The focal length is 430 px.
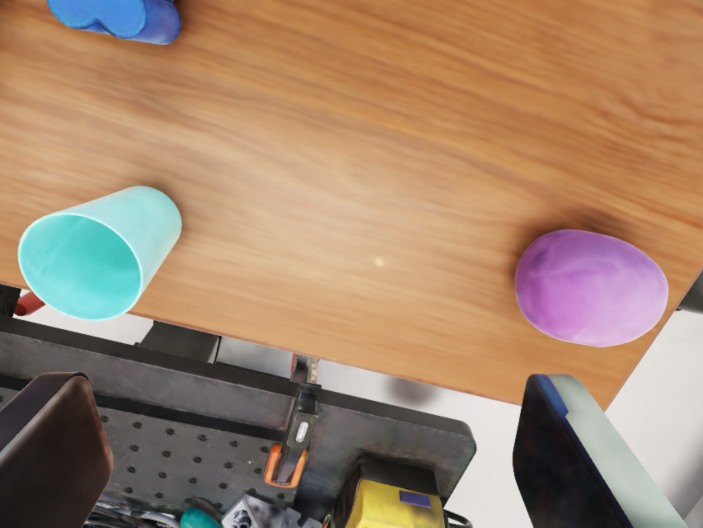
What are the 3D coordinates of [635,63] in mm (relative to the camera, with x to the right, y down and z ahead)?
(139, -97, 212)

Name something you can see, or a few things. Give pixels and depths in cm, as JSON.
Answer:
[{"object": "purple rounded toy", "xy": [577, 276], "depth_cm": 20.3}, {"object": "teal cup", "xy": [85, 280], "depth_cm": 20.2}]

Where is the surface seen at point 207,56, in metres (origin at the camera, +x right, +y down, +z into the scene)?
(-0.069, -0.098, 0.205)

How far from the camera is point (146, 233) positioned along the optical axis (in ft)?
0.616

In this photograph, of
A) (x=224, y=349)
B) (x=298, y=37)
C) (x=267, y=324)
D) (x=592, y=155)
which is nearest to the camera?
(x=298, y=37)

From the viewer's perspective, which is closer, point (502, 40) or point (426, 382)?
point (502, 40)

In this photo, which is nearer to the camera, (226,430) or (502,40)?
(502,40)

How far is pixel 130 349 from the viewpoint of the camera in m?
0.339

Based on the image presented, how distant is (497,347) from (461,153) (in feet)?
0.418

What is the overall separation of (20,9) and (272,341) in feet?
0.676

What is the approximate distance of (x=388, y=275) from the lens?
0.254 m

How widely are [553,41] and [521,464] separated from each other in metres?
0.205

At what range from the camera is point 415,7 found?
0.200 metres

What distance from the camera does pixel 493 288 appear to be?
0.259 metres

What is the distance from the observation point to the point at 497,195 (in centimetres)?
23.6

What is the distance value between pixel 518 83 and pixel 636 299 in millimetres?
117

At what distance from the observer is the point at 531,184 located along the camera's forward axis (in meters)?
0.234

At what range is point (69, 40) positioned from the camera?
0.660 feet
